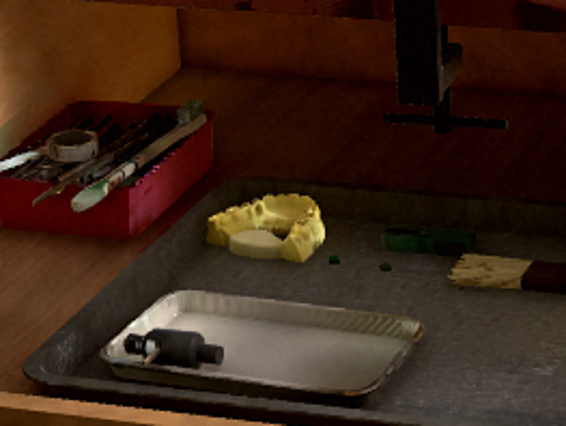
the yellow dental cast seen at (295, 222) depth from viewpoint ... 1.6 m
pixel (274, 84) depth from viewpoint ... 1.9 m
pixel (76, 115) depth from viewpoint ... 1.8 m
pixel (401, 136) depth from viewpoint ... 1.8 m
pixel (437, 121) depth from viewpoint ... 1.6 m
pixel (209, 138) depth from viewpoint ... 1.8 m
farther of pixel (526, 390) and pixel (524, 194) ... Pixel (524, 194)
spatial distance pixel (76, 115) to pixel (401, 136) ... 0.2 m
